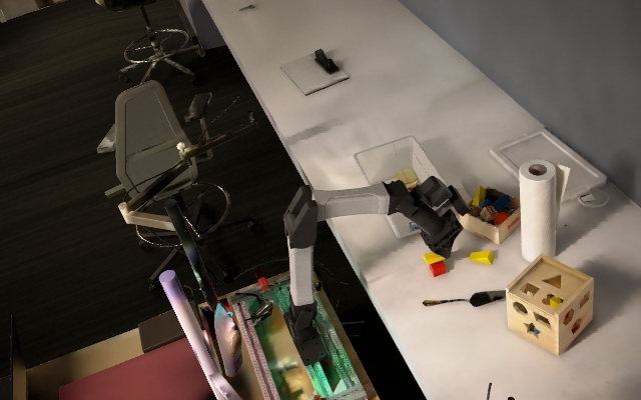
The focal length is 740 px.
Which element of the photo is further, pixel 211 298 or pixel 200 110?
pixel 200 110

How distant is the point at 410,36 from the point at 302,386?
64.81 inches

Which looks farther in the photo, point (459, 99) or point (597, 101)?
point (459, 99)

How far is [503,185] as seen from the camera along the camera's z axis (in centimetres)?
219.0

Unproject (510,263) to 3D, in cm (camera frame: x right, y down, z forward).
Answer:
(50.2, 16.8, 194.4)

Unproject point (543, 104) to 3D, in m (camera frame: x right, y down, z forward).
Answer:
(0.704, -0.302, 2.324)

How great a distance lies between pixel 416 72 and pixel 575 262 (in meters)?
1.14

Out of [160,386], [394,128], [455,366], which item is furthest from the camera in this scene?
[394,128]

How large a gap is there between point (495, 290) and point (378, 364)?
131.4 cm

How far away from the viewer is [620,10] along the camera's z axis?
1770 mm

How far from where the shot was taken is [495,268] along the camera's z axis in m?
1.94

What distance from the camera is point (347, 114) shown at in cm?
266.4

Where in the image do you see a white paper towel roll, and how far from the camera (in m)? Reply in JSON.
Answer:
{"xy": [534, 199], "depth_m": 1.786}

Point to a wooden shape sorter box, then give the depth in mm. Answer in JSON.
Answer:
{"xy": [577, 297], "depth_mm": 1639}

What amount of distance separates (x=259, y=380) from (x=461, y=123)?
1.11m

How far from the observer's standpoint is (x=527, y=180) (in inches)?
69.42

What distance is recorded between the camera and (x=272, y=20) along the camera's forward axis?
11.185ft

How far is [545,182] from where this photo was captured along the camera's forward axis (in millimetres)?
1749

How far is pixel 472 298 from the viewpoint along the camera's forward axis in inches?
73.80
